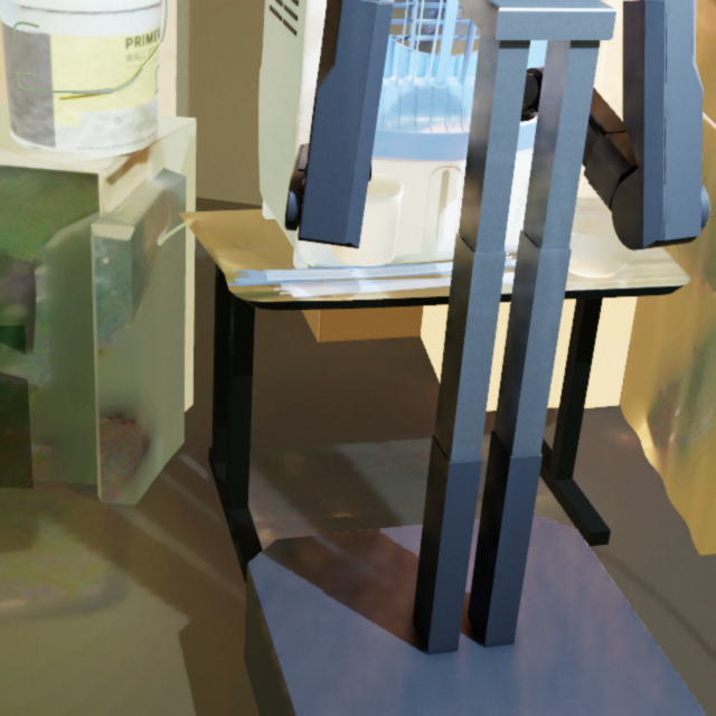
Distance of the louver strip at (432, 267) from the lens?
2.5m
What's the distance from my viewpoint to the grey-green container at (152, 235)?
2.6m
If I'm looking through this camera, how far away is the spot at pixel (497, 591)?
2.0m
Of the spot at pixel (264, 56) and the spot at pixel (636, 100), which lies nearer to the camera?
The spot at pixel (636, 100)
